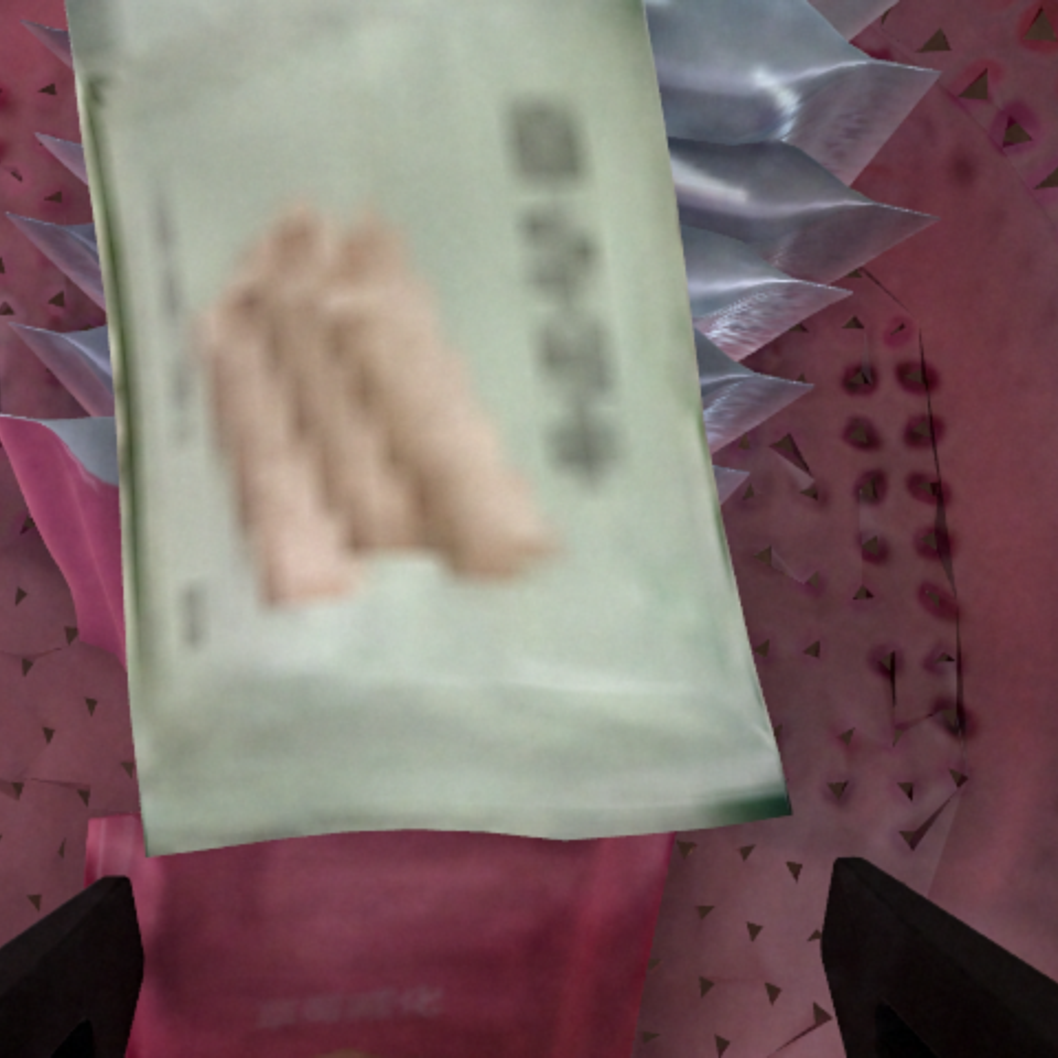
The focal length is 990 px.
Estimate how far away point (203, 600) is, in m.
0.091
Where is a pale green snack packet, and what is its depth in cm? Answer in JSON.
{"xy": [450, 236], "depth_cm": 8.7}
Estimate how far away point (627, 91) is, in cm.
8.7
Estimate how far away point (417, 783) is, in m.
0.090
